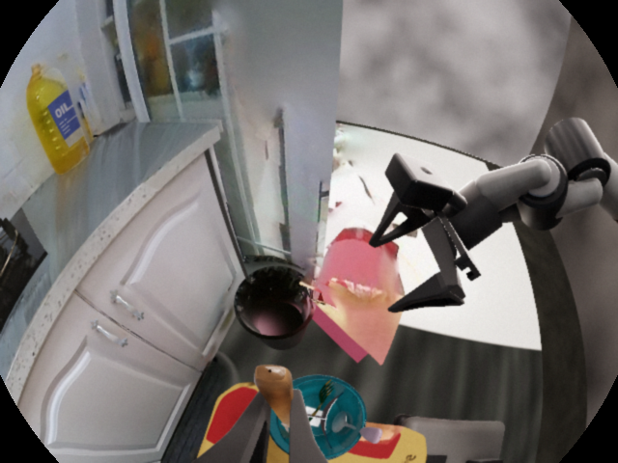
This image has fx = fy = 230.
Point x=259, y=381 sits 62 mm from the camera.
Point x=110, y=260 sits 313 mm from the camera.
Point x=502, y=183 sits 150 mm from the camera.
